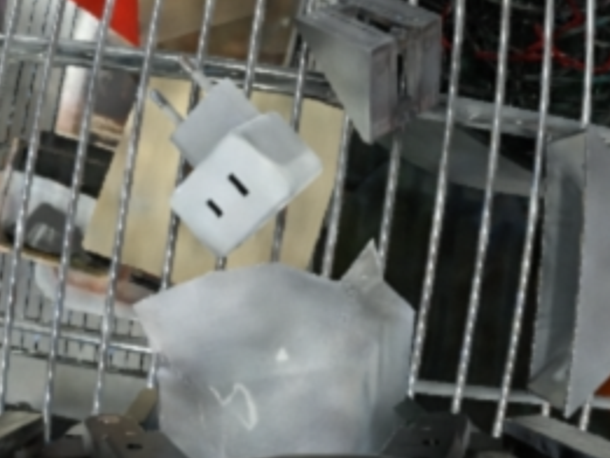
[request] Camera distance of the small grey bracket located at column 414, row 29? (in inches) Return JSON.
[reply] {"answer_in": 9.0}
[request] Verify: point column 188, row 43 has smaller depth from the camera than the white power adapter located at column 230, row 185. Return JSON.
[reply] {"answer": false}
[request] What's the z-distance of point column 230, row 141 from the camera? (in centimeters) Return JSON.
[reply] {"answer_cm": 21.0}
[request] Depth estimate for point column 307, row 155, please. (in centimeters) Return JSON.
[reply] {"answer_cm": 23.0}
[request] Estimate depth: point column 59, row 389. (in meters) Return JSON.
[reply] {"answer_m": 0.922}
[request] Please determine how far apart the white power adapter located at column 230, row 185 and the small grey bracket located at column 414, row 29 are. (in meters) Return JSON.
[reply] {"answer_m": 0.086}
